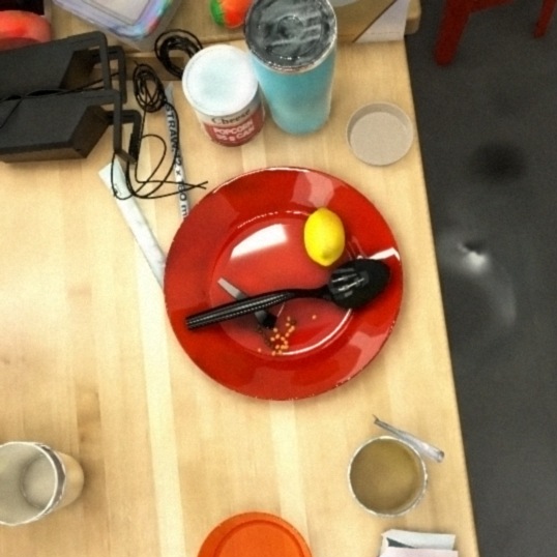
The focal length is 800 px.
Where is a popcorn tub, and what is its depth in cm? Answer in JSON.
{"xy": [251, 124], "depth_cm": 88.4}
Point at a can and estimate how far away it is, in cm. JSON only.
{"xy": [396, 465], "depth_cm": 85.2}
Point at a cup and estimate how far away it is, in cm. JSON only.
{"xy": [77, 484], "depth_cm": 83.0}
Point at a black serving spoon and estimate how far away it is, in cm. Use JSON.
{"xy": [353, 288], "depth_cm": 88.0}
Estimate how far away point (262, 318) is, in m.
0.879
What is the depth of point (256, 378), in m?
0.860
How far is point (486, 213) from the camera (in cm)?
193.2
